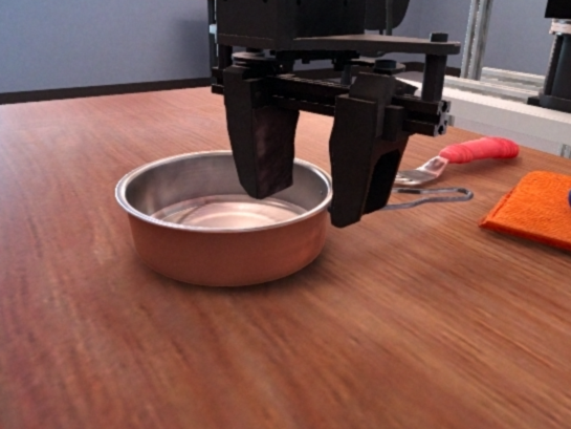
> How far apart, point to point, are the fork at (488, 145) and pixel (430, 215)?
~108 mm.
> How far apart, point to point, are pixel (299, 4) and pixel (255, 297)?
~111 mm.
> How far apart, point to point, are pixel (506, 297) and pixel (270, 261)?
~96 mm.
> How far apart, point to point, are pixel (372, 411) and pixel (292, 256)?
~73 mm.
> What depth does the camera see the fork at (488, 145) at?
~342 mm.
